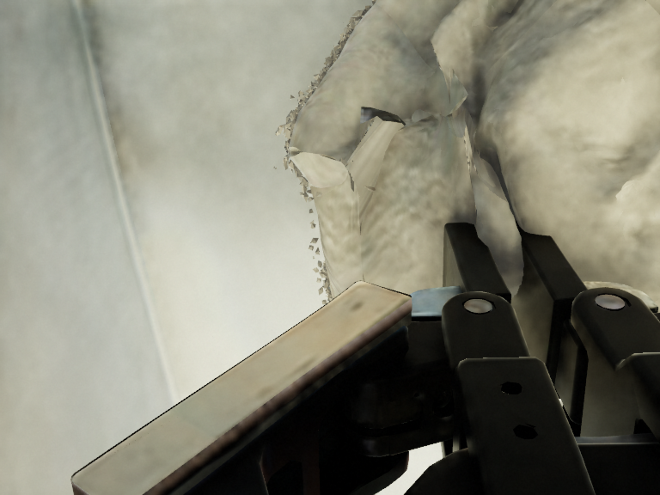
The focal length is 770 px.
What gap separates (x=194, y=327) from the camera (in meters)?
0.334

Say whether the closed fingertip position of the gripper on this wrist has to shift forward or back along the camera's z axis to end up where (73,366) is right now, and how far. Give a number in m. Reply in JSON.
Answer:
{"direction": "forward", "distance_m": 0.079}

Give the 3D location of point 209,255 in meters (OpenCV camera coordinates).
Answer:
(-0.050, 0.003, 0.317)

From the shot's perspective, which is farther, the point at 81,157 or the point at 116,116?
the point at 116,116

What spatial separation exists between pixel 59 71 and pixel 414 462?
0.224 metres

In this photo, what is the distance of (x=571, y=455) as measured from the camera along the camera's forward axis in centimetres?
8.5

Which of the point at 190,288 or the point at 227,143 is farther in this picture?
the point at 190,288

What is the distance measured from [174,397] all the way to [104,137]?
4.74 inches

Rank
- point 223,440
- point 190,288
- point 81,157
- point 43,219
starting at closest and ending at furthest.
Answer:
point 223,440 → point 43,219 → point 81,157 → point 190,288

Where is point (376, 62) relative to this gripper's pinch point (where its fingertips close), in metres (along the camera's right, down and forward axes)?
(-0.024, -0.051, 0.024)

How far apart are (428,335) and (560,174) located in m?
0.050

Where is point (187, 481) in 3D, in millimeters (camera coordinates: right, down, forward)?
(-16, 27, 88)

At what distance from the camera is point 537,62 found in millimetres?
162

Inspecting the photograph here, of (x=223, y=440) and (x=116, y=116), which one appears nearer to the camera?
(x=223, y=440)

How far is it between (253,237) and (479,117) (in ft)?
0.492

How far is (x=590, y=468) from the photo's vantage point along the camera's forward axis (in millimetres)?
93

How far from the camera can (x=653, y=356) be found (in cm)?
10.3

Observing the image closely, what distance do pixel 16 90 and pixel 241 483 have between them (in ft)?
0.581

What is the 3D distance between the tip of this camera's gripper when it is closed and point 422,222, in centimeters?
1.8

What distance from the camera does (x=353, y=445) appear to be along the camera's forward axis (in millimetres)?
126

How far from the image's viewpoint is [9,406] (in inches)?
8.31

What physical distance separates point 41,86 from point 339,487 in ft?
0.581

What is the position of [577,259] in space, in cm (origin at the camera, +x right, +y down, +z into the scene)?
(5.1, 0.3, 15.8)

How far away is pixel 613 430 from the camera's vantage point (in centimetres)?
11.1

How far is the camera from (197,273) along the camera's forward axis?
1.056 feet

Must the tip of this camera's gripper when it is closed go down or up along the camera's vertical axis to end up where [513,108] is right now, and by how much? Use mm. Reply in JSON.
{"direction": "up", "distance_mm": 32}

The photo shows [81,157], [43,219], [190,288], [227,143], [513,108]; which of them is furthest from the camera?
[190,288]
